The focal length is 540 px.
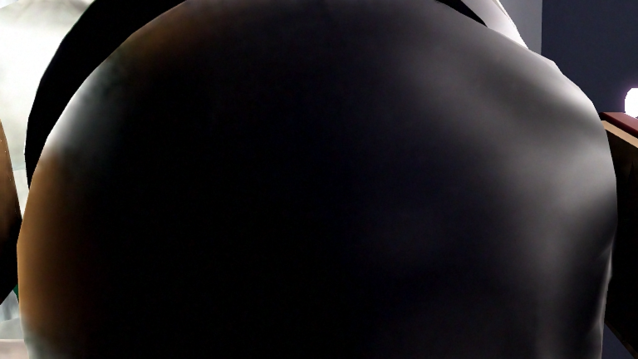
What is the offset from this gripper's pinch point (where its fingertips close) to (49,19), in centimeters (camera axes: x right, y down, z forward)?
(-8.0, -5.1, 9.1)

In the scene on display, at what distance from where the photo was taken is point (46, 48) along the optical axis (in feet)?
0.519

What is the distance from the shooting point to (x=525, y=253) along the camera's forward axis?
48 mm

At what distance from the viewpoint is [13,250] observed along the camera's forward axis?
70 mm

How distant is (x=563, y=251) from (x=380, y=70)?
0.024 m

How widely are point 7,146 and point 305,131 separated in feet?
0.146

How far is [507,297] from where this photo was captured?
47mm

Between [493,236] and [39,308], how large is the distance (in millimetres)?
45

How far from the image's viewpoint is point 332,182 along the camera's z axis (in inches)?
1.81

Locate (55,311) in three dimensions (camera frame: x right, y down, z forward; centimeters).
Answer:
(-2.6, 1.3, 5.3)

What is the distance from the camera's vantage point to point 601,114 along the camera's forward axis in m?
0.073

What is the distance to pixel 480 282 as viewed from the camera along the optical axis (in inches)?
1.82

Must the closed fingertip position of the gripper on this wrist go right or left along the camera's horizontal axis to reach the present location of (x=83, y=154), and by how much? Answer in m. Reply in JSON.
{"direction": "left", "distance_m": 0.021}

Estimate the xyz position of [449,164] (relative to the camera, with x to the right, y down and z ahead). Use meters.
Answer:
(0.011, -0.001, 0.047)

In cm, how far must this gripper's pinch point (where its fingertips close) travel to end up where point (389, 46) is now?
2.8

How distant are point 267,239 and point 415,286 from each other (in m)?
0.013

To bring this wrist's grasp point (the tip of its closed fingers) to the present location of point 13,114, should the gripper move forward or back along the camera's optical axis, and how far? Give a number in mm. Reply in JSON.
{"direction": "forward", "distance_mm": 84}

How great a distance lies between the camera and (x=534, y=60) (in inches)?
2.44

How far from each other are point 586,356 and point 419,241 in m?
0.023

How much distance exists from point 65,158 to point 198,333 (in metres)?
0.024

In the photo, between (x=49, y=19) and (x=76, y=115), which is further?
(x=49, y=19)

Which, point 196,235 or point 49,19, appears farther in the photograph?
point 49,19

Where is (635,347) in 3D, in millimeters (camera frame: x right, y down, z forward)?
(36, 19, 62)

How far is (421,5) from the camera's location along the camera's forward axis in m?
0.060
